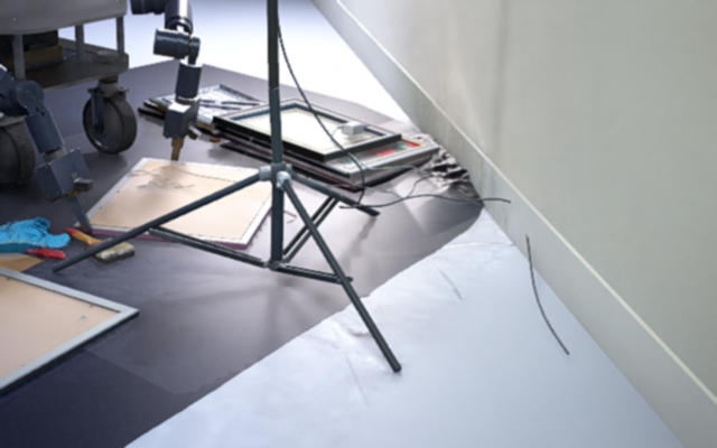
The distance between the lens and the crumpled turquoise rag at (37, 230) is 2.52 m.
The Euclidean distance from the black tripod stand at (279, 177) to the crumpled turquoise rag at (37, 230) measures 0.58 m.
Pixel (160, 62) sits 4.09 m from the camera.
